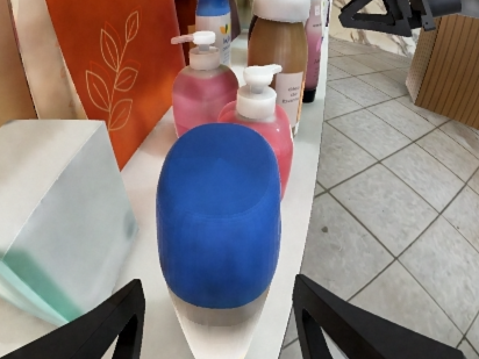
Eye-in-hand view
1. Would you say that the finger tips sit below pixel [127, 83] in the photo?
Yes.
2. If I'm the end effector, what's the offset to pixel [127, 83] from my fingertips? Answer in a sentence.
To touch pixel [127, 83], the robot must shift its gripper 3.4 inches to the left, 3.1 inches up and 7.9 inches forward.
